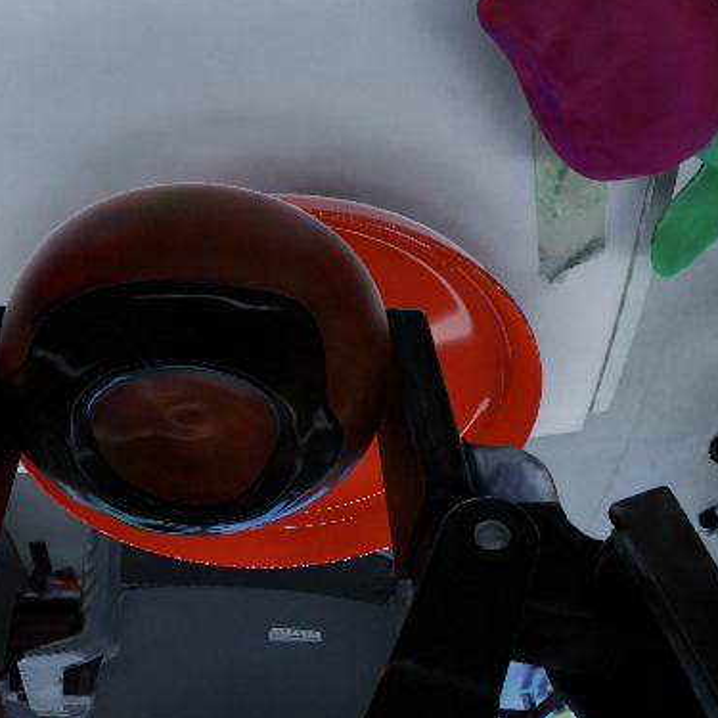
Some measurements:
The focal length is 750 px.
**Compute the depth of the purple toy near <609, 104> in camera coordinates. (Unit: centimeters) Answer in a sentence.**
It's about 15.0 cm away.

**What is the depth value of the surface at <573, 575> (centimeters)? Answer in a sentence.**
It's 8.6 cm away.

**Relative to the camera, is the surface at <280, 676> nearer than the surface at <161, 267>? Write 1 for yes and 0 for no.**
0

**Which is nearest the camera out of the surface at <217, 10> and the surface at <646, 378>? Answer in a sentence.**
The surface at <217, 10> is nearer the lens.

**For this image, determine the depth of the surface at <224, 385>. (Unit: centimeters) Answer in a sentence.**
It's about 9.8 cm away.

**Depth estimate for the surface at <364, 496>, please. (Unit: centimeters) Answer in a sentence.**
The camera is 31.2 cm from the surface at <364, 496>.

